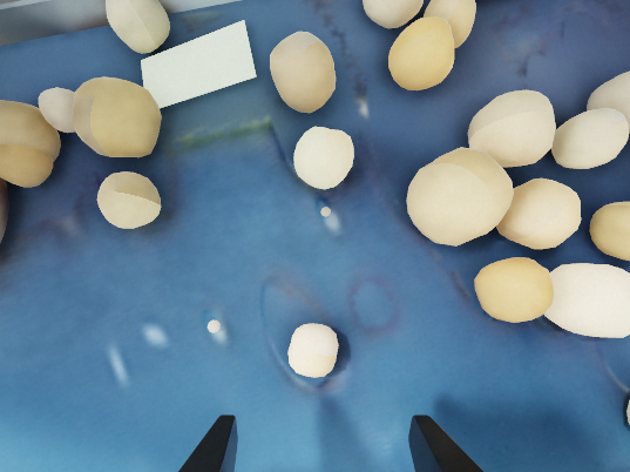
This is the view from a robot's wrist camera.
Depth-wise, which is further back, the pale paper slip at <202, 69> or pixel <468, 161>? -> That's the pale paper slip at <202, 69>.
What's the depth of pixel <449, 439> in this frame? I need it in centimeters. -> Roughly 7.6 cm.
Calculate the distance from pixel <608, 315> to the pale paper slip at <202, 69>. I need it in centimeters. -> Straight line: 20.3 cm.
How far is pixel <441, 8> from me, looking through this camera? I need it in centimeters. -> Pixel <441, 8> sits about 15.2 cm away.
